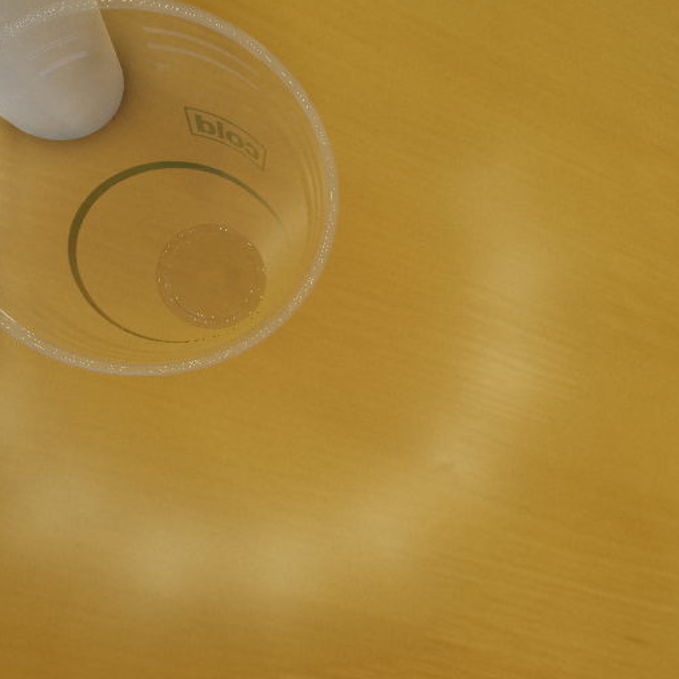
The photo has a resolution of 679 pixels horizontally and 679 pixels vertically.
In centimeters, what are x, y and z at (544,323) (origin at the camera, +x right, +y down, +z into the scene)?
(11.7, -0.9, 23.3)

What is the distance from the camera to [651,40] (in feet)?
0.832

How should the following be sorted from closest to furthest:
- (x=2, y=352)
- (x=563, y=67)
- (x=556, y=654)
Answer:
(x=2, y=352) < (x=556, y=654) < (x=563, y=67)

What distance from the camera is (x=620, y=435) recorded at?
23.6cm

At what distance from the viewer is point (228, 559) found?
8.06 inches

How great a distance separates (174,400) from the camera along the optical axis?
0.206 m

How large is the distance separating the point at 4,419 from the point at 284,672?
176 mm

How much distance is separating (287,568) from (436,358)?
0.425 ft

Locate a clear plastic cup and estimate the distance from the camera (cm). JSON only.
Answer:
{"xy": [51, 210], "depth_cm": 13.4}

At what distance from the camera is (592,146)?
0.244 m

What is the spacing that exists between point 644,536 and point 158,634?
0.262 metres

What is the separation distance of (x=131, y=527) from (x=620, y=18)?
1.299 feet

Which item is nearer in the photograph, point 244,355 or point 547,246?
point 244,355

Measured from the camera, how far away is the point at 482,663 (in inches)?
8.59

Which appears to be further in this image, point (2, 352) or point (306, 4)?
point (306, 4)

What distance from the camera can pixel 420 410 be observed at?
221 mm

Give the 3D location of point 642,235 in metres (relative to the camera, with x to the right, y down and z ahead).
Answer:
(0.182, -0.062, 0.245)

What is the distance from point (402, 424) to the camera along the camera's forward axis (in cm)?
21.9
